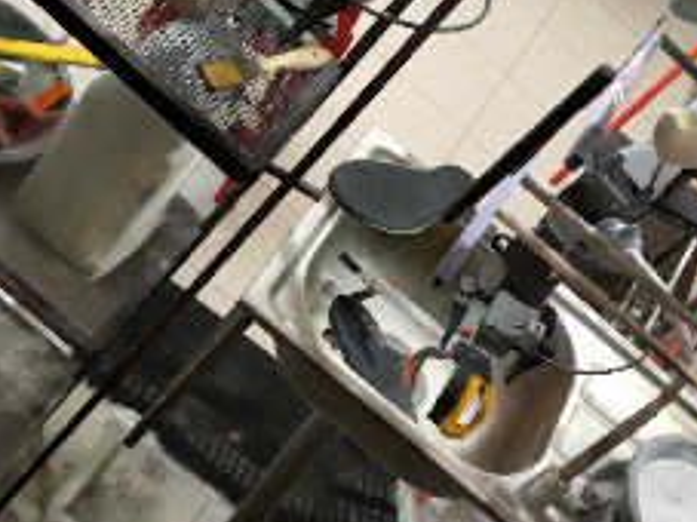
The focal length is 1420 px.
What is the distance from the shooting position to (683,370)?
1254mm

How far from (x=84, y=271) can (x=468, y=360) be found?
501mm

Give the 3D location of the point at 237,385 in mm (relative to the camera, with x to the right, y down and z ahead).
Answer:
(-190, 214, 2437)

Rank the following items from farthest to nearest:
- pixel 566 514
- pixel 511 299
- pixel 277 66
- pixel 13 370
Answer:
pixel 13 370
pixel 511 299
pixel 566 514
pixel 277 66

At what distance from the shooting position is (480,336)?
1578mm

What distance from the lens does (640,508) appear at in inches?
61.14

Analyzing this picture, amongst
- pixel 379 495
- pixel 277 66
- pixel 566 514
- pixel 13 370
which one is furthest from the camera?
pixel 379 495

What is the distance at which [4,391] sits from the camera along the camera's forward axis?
76.34 inches

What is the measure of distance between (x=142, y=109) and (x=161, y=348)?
1037 mm

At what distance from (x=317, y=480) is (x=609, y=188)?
1.021m

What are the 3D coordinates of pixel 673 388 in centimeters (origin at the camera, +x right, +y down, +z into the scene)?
(31.8, 12.5, 140.3)

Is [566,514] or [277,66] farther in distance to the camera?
[566,514]

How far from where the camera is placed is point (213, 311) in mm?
2498

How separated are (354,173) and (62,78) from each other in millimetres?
353

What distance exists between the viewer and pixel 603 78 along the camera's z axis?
109.3cm

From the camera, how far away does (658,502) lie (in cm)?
157.4

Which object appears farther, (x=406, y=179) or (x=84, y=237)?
(x=406, y=179)

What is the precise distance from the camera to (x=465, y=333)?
5.858ft

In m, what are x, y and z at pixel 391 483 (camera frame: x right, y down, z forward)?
(0.076, 0.393, 2.507)

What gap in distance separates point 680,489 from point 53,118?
2.689 ft

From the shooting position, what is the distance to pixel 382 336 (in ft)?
5.589

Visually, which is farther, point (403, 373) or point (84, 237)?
point (403, 373)

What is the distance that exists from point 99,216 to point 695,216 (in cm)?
91.2
